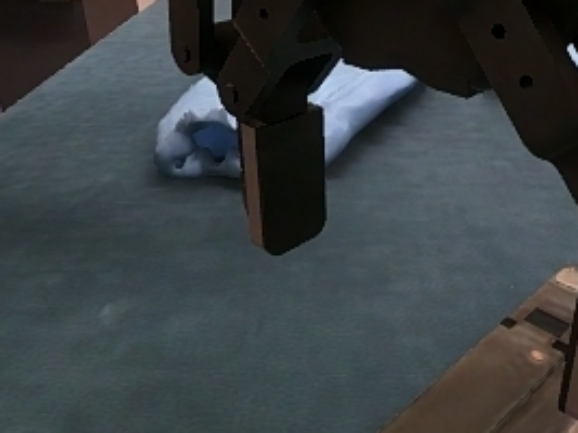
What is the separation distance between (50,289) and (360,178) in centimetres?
17.1

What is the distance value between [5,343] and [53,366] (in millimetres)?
28

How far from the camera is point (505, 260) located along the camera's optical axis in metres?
0.320

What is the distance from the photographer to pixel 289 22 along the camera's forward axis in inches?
5.55

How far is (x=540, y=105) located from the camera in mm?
105

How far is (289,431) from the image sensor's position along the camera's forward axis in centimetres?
24.2

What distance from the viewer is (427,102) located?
0.503 m

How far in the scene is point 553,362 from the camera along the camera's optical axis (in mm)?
235

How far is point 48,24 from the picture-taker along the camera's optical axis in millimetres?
869

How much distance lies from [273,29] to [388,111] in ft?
1.169

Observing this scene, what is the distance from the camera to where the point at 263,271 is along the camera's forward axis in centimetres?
32.8

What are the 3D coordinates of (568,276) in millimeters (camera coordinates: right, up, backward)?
(115, -25, -277)

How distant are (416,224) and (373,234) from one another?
2.4 cm

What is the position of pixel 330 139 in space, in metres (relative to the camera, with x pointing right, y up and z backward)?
(0.024, 0.043, -0.394)

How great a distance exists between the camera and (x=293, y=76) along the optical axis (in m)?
0.177

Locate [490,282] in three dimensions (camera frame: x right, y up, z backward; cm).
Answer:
(9.1, -3.0, -30.6)

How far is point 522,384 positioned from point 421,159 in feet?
0.702

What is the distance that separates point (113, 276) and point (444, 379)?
16.7cm
